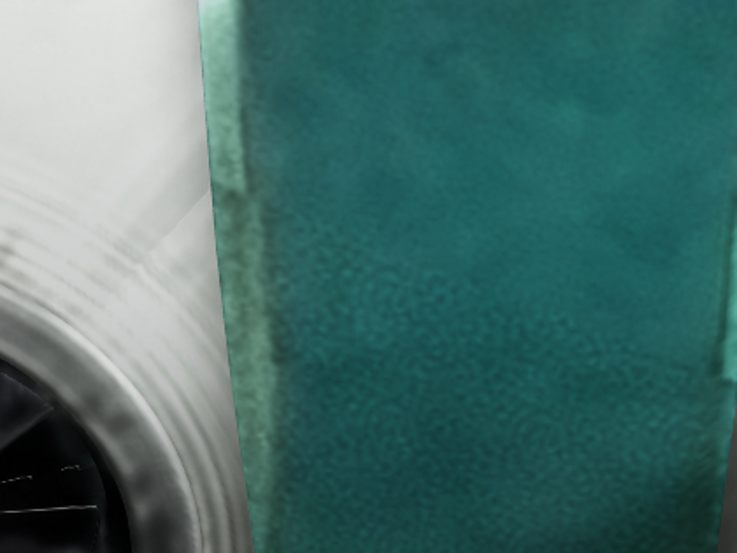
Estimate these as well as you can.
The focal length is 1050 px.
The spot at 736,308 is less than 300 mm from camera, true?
Yes.
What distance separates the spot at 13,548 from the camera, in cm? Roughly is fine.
21 cm.
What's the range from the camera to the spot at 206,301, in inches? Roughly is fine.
7 in.
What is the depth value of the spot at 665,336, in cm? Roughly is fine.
15 cm.
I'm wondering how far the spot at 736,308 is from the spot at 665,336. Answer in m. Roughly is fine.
0.01 m.
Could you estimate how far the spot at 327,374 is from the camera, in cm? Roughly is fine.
16 cm.
